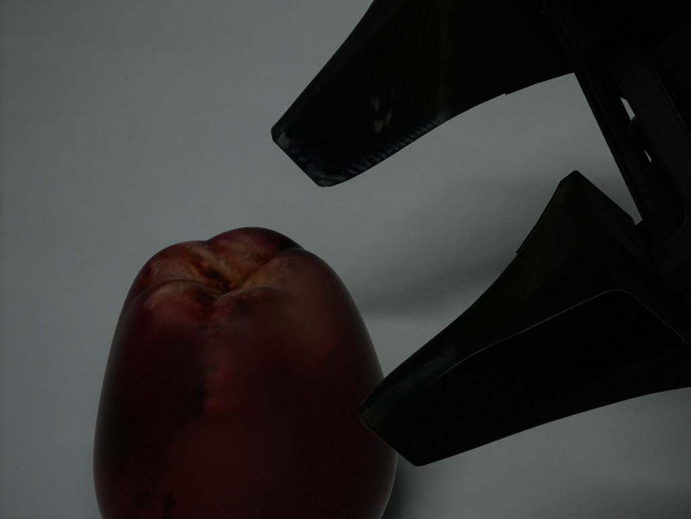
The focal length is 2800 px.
pixel [179, 469] camera distance (inches): 24.8
Euclidean distance pixel [553, 309] to pixel [179, 469] (inches): 4.2
larger camera distance pixel [62, 225] or pixel [324, 146]: pixel [62, 225]
closest between pixel [597, 428] and pixel [553, 309]: pixel [553, 309]
true distance pixel [62, 225] to pixel [438, 15] (inches): 6.5
